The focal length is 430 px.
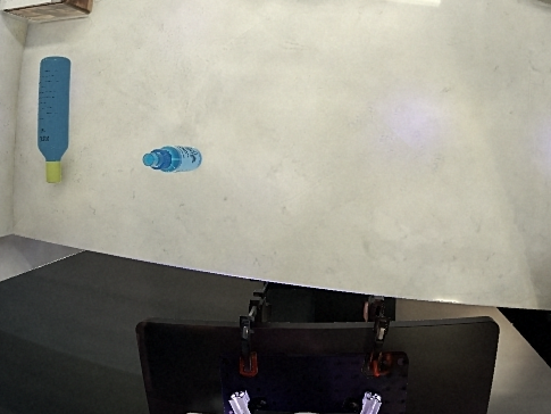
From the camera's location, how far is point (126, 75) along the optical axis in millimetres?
544

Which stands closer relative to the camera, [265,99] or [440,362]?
[265,99]

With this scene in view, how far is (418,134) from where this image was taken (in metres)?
0.490

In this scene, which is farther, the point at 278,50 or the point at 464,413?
the point at 464,413

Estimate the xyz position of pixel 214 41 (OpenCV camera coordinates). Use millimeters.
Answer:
(-79, -213, 519)

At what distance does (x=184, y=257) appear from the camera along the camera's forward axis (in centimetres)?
55.9

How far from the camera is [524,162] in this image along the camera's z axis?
470 millimetres

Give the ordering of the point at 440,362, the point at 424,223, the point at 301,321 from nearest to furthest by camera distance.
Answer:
the point at 424,223
the point at 440,362
the point at 301,321

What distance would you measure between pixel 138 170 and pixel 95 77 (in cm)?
15.1

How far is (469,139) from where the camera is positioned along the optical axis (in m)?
0.480

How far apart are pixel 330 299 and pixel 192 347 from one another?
77.1 centimetres

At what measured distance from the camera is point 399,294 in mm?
516

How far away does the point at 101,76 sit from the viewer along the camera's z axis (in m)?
0.551

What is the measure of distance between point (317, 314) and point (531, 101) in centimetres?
106.6

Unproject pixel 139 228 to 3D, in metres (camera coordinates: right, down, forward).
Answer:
(-0.187, 0.029, 0.566)

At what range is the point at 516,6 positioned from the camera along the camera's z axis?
447 mm

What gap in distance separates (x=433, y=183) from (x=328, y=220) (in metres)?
0.136

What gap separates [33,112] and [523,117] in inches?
27.37

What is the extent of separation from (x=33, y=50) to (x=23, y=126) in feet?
0.402

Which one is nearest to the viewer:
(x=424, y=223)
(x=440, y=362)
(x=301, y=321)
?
(x=424, y=223)

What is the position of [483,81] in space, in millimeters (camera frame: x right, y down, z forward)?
(257, -154, 468)

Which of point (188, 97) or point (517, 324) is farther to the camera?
point (517, 324)

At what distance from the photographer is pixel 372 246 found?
0.515 m
